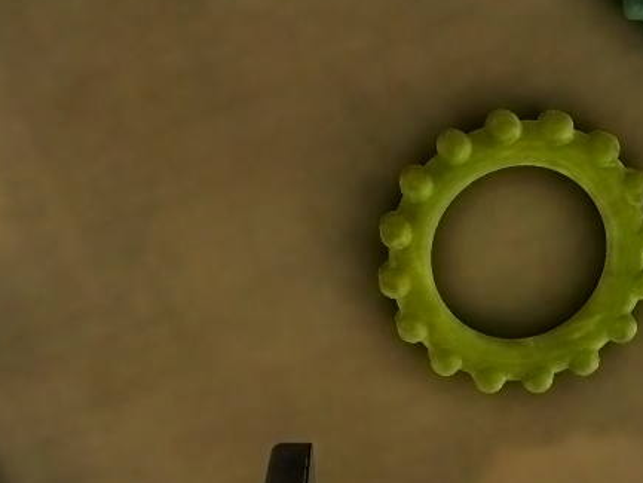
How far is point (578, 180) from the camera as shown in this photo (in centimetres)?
21.0

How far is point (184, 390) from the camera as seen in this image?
231 millimetres

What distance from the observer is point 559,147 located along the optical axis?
0.675 feet

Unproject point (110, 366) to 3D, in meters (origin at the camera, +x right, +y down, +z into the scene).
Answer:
(-0.052, 0.031, 0.230)

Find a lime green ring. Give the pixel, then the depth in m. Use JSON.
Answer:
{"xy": [489, 367], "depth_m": 0.217}

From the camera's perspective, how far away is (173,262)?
22.4 cm

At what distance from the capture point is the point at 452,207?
0.219m

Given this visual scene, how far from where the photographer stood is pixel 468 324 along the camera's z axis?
0.738 feet

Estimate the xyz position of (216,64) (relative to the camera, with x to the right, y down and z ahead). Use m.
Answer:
(-0.024, -0.040, 0.214)

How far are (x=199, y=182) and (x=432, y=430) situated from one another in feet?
0.278

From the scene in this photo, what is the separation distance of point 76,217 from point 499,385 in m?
0.108

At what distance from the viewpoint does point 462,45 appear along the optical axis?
211mm

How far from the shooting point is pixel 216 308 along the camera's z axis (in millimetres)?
226

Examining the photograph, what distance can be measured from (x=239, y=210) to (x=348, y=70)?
4.1cm

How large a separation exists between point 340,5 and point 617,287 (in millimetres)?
90
